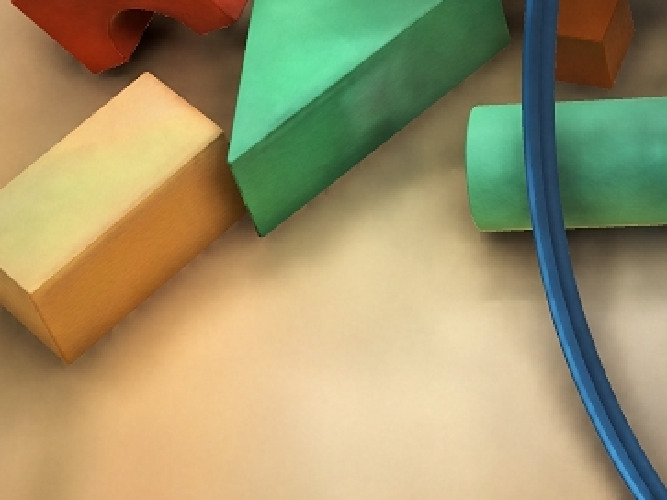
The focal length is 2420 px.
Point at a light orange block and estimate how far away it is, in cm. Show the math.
Position in the image: (78, 241)
Edges: (2, 304), (213, 123)
Apparent span = √((213 − 2)² + (304 − 123)²) = 278 px
Physical span ≈ 8.3 cm
Depth = focal length × physical span ÷ apparent span = 2420 × 8.3 ÷ 278 = 72.3 cm
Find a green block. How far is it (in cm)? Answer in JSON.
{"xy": [327, 100], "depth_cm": 71.3}
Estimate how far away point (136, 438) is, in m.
0.69
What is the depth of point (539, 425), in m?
0.67
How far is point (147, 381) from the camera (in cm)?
70.3
